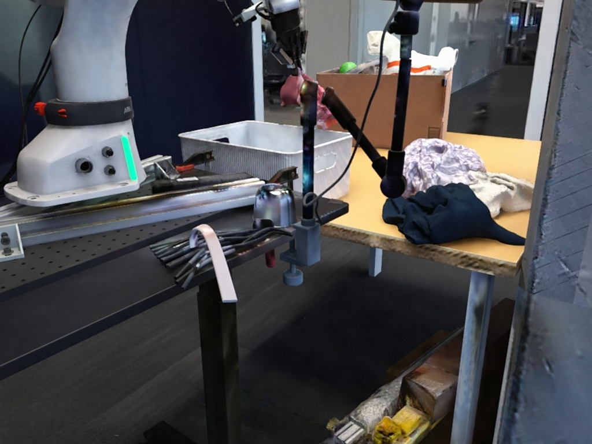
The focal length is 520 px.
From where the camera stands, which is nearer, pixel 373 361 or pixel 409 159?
pixel 409 159

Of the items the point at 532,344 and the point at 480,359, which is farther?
the point at 480,359

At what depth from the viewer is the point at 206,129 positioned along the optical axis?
142.7 cm

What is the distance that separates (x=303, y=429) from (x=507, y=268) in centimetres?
89.6

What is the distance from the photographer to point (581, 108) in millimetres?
854

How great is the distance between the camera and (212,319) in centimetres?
117.4

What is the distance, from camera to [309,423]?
63.52 inches

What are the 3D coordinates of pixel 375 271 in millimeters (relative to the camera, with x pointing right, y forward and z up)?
(395, 2573, -246)

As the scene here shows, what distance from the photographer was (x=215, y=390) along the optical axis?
1.243 meters

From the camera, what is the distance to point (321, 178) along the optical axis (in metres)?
1.265

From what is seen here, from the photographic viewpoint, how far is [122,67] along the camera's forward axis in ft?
2.716

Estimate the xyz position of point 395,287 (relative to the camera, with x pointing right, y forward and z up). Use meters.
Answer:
(0.475, 2.465, -0.313)

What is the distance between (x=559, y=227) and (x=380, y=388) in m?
0.673

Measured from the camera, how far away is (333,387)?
1.778m

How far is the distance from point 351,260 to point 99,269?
6.934ft

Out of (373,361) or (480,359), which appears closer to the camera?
(480,359)

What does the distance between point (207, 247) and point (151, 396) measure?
117.0 cm
